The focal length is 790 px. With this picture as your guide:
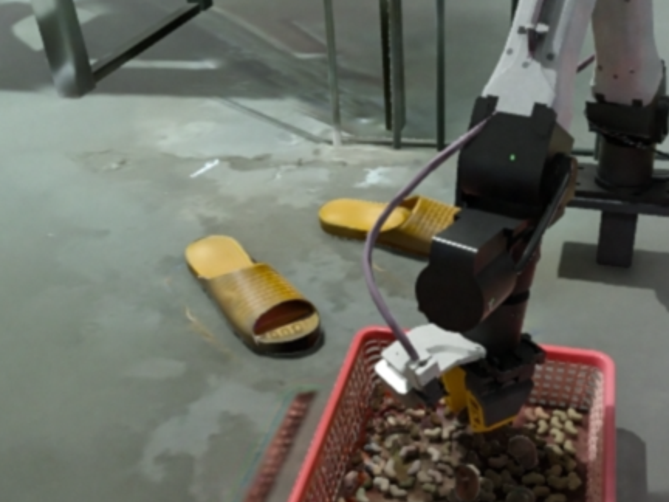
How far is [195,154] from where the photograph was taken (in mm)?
1364

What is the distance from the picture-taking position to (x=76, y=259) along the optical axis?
3.671ft

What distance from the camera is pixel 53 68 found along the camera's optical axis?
1.606m

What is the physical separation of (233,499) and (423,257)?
1.408ft

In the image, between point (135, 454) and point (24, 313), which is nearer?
point (135, 454)

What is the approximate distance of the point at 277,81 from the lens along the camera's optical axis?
1.609 metres

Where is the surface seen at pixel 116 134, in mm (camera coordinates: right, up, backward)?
(-405, 218, -1466)

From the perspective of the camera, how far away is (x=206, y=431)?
0.821 meters

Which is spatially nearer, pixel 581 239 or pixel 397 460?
pixel 397 460

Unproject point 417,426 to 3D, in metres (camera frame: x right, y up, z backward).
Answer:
(0.080, -0.169, -0.763)

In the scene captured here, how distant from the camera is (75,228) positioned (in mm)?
1191

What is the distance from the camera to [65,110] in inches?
62.33

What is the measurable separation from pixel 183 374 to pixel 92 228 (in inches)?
15.30

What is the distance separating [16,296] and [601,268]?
764mm

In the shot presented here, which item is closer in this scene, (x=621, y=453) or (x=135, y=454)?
(x=621, y=453)

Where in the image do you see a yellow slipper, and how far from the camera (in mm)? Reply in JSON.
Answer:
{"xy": [257, 302], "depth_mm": 922}

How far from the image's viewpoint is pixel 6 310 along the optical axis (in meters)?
1.032

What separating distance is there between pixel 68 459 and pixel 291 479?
9.25 inches
